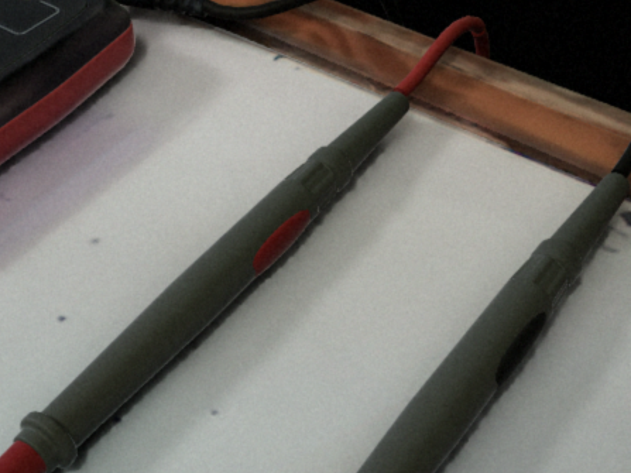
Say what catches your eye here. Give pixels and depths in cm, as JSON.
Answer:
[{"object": "grey-green multimeter probe", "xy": [424, 431], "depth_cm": 18.9}, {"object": "red multimeter probe cable", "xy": [401, 88], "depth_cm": 25.6}, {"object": "red-accented multimeter probe", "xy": [127, 356], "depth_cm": 20.3}]

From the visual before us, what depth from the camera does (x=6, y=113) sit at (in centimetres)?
24.7

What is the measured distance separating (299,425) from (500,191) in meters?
0.070

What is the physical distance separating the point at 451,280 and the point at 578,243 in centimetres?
2.4

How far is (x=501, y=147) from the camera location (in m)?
0.253

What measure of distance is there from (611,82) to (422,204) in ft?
3.047

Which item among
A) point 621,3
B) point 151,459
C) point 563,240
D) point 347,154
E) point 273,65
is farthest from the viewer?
point 621,3

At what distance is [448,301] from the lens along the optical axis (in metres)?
0.222

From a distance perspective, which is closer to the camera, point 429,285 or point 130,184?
point 429,285

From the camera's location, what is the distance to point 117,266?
0.232 metres

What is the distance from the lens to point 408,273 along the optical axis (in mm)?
227

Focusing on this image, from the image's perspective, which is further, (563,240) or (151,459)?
(563,240)

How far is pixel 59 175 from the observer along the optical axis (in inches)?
9.94

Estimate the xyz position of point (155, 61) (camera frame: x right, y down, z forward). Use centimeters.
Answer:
(-3.7, -4.0, 28.1)

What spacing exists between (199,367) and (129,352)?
0.57 inches

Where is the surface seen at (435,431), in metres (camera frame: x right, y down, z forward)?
(0.019, 0.030, 0.189)

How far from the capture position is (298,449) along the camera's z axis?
0.199 metres

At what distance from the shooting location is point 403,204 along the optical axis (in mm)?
242
